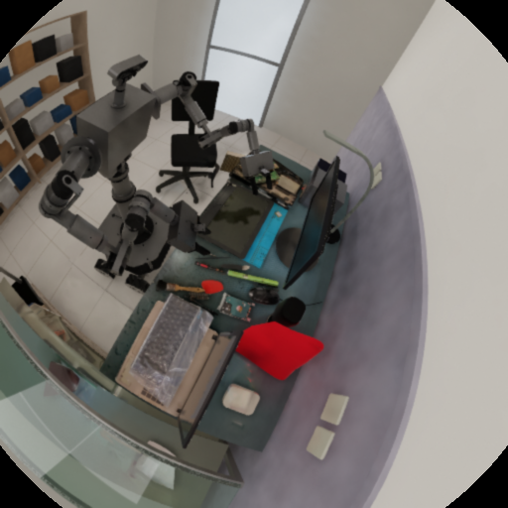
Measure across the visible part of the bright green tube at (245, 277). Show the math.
Actual size ≈ 20.8 cm
Edge pixels: (227, 273), (277, 285)
Size in pixels = √((277 − 227)² + (285 − 273)²) = 51 px
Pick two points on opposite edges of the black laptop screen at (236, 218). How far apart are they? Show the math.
Actual size ≈ 18.1 cm
Edge pixels: (220, 209), (254, 228)
Size in pixels = √((254 − 220)² + (228 − 209)²) = 39 px
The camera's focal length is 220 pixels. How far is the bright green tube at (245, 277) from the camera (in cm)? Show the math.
Distance = focal length × actual size ÷ size in pixels = 220 × 20.8 ÷ 51 = 89.7 cm
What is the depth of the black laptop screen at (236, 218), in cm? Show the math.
Distance = focal length × actual size ÷ size in pixels = 220 × 18.1 ÷ 39 = 102.1 cm
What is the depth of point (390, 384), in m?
0.34
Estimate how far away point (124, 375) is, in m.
0.57
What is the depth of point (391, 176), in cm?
79.8
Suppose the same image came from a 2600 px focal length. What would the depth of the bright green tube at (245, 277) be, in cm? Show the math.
Distance = focal length × actual size ÷ size in pixels = 2600 × 20.8 ÷ 51 = 1060.4 cm
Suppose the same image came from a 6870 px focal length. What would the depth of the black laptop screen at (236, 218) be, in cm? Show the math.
Distance = focal length × actual size ÷ size in pixels = 6870 × 18.1 ÷ 39 = 3188.4 cm
